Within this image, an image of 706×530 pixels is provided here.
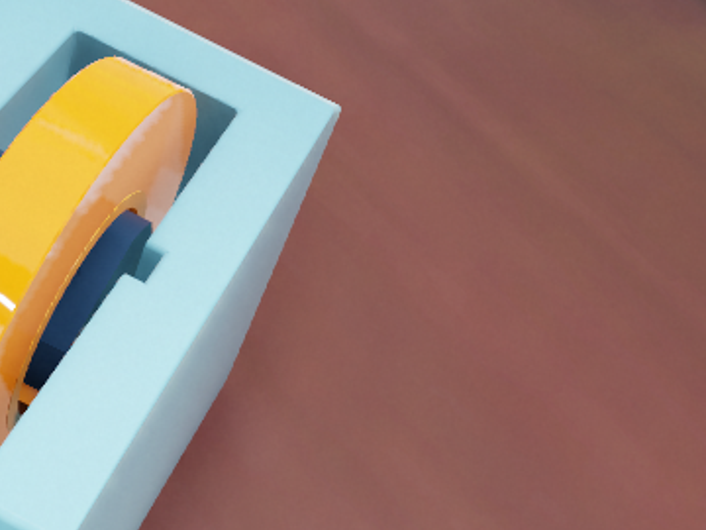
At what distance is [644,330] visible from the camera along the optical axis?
25.8 cm

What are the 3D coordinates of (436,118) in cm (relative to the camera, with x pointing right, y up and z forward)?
(1.8, 3.1, 28.5)

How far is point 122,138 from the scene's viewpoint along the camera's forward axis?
0.433ft

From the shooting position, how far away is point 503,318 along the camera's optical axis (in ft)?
0.809

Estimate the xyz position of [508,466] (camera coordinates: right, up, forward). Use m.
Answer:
(0.025, -0.032, 0.222)

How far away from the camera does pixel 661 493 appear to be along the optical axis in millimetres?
229

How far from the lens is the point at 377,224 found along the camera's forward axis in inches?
9.97

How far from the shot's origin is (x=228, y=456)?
0.669 ft

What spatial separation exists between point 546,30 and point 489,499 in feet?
0.486

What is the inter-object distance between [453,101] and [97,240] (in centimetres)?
16.1

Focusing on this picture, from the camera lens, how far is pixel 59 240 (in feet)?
0.416

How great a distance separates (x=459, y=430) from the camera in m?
0.223

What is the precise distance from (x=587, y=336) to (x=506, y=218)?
3.1 cm

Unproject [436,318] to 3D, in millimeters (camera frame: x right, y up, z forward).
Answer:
(15, -9, 240)

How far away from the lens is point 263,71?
168mm

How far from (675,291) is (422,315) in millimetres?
59
